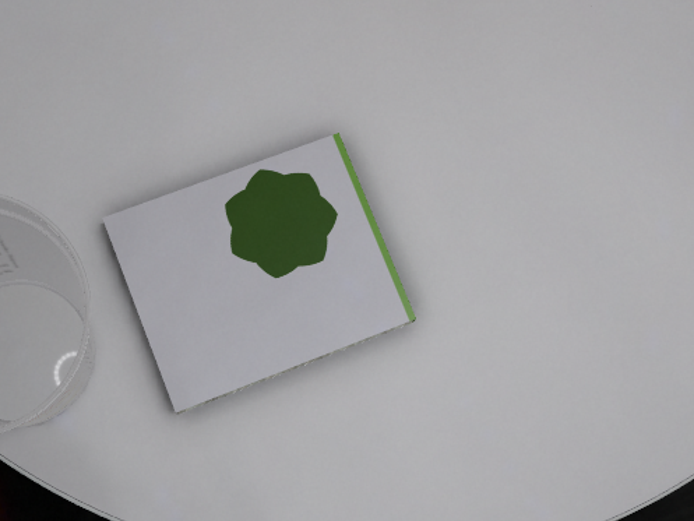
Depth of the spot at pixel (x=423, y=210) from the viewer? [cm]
55.2 cm.
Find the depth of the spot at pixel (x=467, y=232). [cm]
55.1 cm.
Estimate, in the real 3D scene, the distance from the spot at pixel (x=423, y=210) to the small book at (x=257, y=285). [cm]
9.0 cm.
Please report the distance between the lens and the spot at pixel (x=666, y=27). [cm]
58.4 cm.
